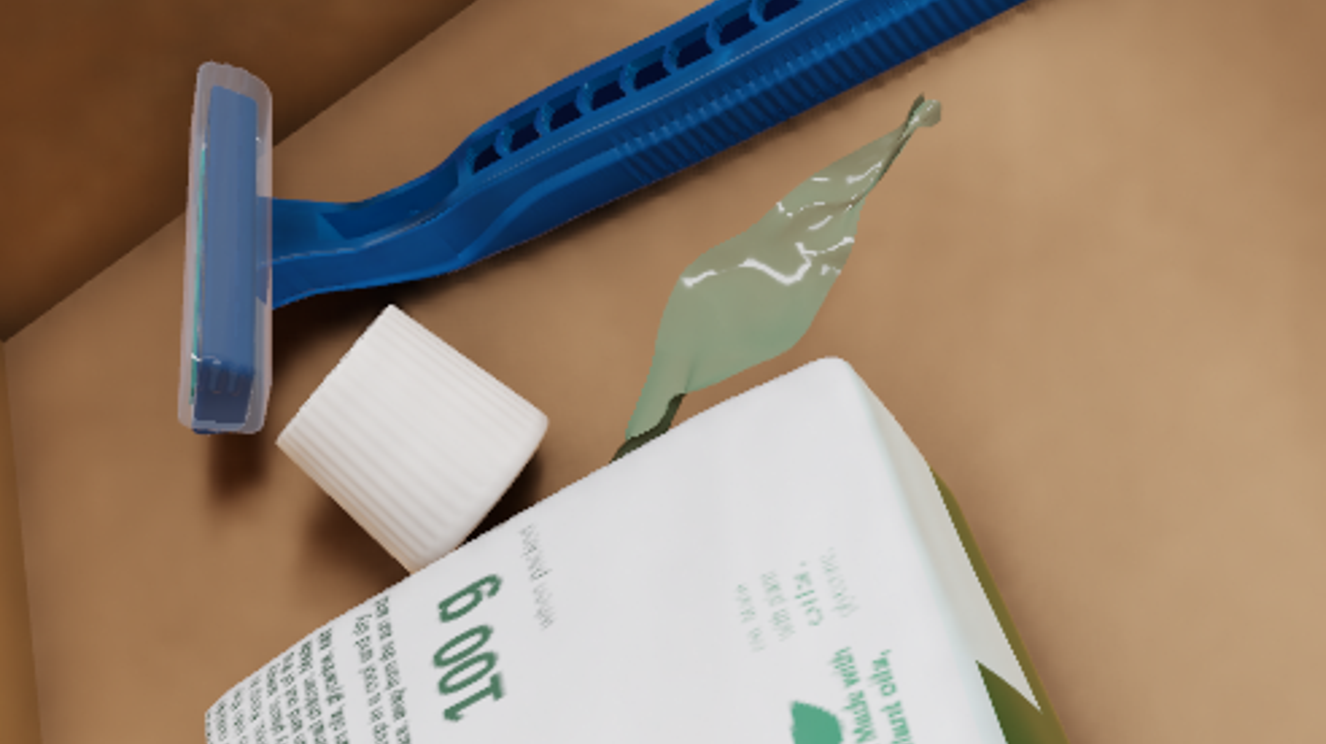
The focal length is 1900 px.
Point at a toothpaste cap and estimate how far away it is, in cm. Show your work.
Position in the image: (405, 473)
Edges: (331, 373), (493, 506)
Apparent span = √((493 - 331)² + (506 - 373)²) = 210 px
Physical span ≈ 1.7 cm
Distance from the camera = focal length · physical span / apparent span = 1900 · 1.7 / 210 = 15.4 cm
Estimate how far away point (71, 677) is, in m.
0.192
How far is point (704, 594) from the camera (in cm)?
11.9
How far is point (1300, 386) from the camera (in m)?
0.133
